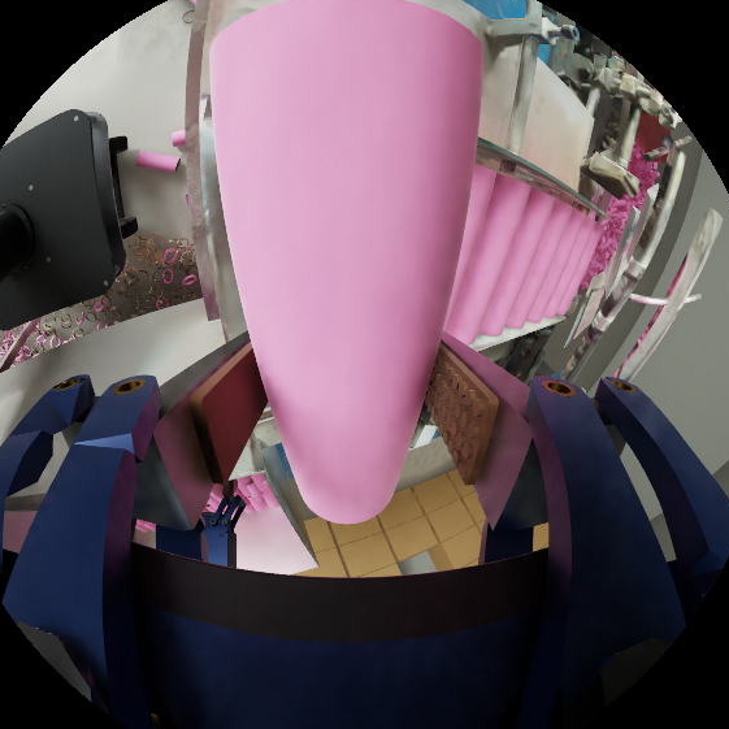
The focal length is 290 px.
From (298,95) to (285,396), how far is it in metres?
0.06

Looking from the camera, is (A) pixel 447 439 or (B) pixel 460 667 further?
(A) pixel 447 439

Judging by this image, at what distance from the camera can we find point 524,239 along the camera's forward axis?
0.23 metres

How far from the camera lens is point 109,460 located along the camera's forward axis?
18mm

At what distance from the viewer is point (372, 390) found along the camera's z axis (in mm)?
61

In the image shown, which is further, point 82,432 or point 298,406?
point 298,406

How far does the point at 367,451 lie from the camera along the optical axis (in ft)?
0.26

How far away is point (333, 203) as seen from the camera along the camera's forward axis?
0.115 ft

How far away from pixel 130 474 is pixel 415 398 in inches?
2.54

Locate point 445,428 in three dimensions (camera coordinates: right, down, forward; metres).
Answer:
(0.020, 0.015, 0.068)

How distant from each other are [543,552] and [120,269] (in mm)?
910

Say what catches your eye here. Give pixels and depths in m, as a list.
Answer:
- pink roll (332,241): 0.039 m

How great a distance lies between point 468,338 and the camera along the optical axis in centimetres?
27.8

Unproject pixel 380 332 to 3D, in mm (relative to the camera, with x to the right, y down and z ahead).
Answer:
(3, -6, 51)

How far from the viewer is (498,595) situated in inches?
0.56

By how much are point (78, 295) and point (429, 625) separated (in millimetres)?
874

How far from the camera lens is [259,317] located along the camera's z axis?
0.177 ft

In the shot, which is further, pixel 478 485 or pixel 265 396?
pixel 265 396
